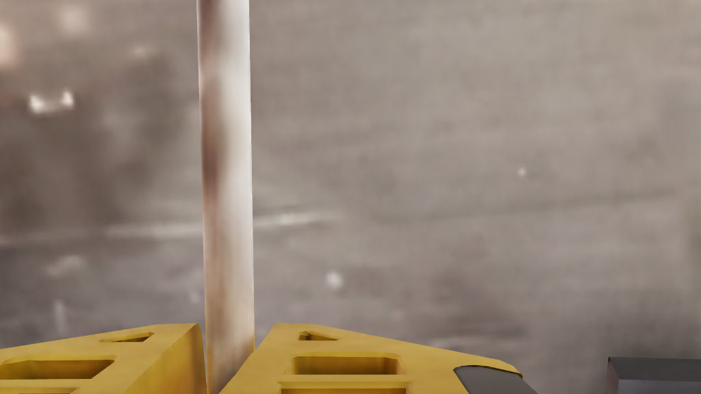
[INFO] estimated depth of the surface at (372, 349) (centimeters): 8
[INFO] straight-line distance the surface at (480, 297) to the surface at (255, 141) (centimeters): 9
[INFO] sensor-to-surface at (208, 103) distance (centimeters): 8
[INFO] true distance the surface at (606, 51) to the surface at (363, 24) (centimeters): 7
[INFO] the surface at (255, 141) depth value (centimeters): 24
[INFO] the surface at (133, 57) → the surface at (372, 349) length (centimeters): 18
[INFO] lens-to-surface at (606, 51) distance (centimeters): 23
